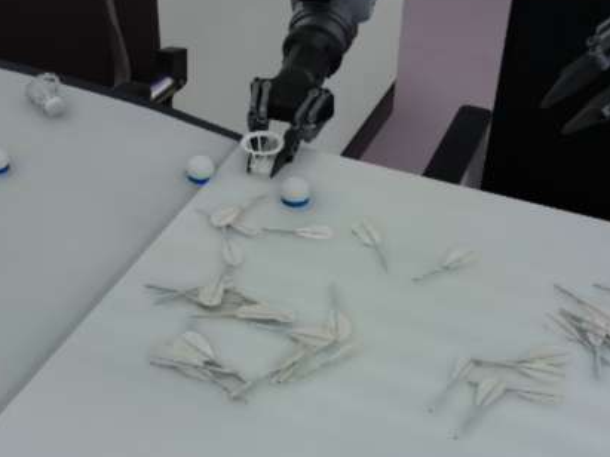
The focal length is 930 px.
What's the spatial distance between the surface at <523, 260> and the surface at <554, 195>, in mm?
approximately 502 mm

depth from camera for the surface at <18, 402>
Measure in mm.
approximately 686 mm

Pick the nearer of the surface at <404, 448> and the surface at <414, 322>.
the surface at <404, 448>

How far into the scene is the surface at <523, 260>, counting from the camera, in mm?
approximately 840 mm

